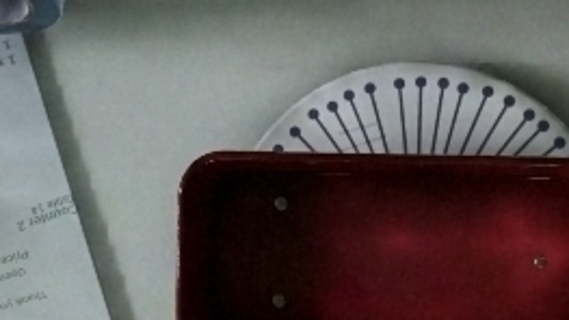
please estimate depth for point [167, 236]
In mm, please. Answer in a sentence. The distance between the camera and point [167, 236] comes out to 358 mm.
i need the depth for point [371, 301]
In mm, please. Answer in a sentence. The range from the camera to point [371, 301] is 313 mm.
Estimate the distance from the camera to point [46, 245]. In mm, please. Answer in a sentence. Relative to the camera, point [46, 245] sits at a depth of 360 mm.
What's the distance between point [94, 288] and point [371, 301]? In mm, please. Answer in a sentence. Between point [94, 288] and point [371, 301], the distance is 87 mm.
